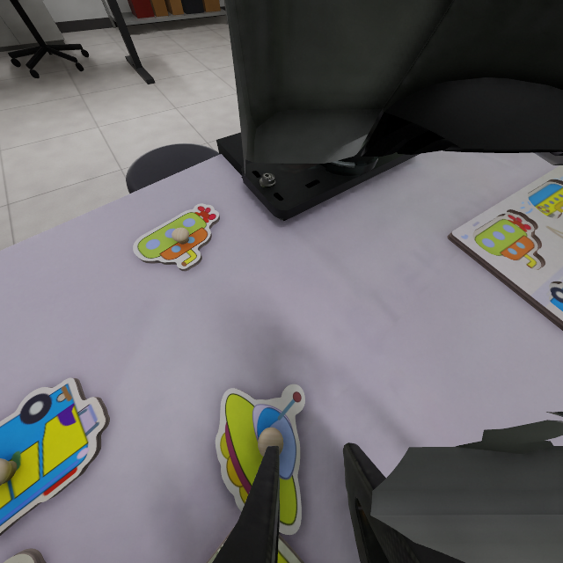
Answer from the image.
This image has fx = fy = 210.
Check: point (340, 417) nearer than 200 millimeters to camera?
Yes.
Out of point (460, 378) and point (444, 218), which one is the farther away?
Point (444, 218).
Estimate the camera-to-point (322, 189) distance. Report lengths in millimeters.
181 millimeters.
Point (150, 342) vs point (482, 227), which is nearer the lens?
Point (150, 342).
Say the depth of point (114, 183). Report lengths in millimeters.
1278 millimeters.
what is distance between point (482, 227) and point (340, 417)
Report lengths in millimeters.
212 millimeters.
